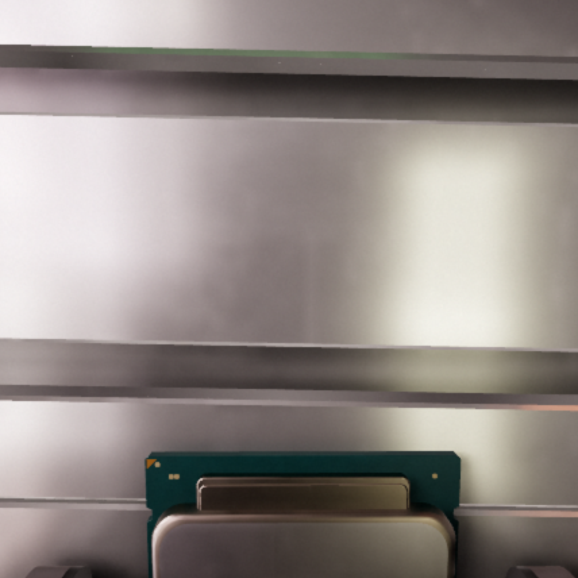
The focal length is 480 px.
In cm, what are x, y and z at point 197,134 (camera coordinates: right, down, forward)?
(-1.3, -2.1, 6.7)

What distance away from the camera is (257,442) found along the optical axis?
0.07m

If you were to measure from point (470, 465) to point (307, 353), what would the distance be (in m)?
0.03

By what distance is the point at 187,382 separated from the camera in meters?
0.08

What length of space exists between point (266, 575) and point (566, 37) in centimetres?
8.4

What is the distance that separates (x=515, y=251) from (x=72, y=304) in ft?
0.21

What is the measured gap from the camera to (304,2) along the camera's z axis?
6.6 centimetres

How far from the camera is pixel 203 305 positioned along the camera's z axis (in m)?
0.07

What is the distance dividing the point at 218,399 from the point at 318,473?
0.02 meters

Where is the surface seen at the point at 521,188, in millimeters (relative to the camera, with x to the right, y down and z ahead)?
(32, -14, 68)

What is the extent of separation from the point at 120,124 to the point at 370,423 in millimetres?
55

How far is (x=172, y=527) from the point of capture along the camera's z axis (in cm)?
6.4

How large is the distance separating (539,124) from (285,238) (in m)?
0.04

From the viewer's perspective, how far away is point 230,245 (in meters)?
0.07

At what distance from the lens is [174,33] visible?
0.216 feet

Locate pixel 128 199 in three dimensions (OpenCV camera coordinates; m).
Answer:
(-0.022, -0.012, 0.067)

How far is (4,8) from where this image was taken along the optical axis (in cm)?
6.5

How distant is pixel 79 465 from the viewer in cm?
6.9
